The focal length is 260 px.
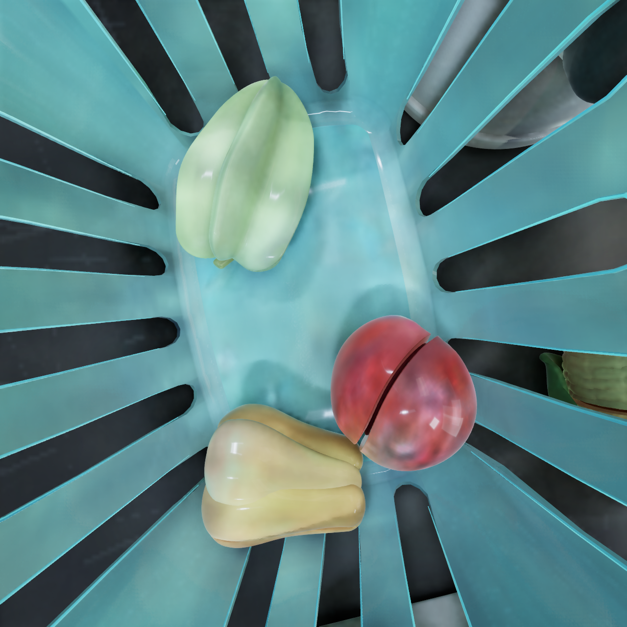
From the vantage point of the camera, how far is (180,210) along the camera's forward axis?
0.330 feet

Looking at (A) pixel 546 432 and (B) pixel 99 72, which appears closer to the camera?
(A) pixel 546 432

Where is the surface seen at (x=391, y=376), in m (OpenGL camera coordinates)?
(0.024, -0.020, -0.082)

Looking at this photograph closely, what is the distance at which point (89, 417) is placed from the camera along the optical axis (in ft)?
0.28

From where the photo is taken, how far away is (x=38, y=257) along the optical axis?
0.485 ft

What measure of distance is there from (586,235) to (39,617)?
35.7 centimetres

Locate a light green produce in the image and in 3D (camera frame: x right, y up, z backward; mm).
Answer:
(229, 197), at (-27, 38, -86)

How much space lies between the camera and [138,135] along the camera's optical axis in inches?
4.49

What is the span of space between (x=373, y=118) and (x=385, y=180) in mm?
28

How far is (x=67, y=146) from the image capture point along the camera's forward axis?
0.313ft

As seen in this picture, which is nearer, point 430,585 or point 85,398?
point 85,398

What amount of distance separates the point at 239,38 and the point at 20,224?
15.5cm

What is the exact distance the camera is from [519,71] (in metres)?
0.06

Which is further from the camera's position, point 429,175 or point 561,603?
point 429,175

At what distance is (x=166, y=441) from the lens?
110 mm

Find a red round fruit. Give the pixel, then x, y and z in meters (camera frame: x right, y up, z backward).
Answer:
[416, 389], at (0.029, -0.022, -0.075)

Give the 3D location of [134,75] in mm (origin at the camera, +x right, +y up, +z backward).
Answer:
(-66, 88, -98)

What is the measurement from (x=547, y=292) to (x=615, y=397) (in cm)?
6.0

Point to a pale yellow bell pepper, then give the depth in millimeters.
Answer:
(258,457), 92 millimeters

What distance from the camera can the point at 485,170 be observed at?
0.397 ft
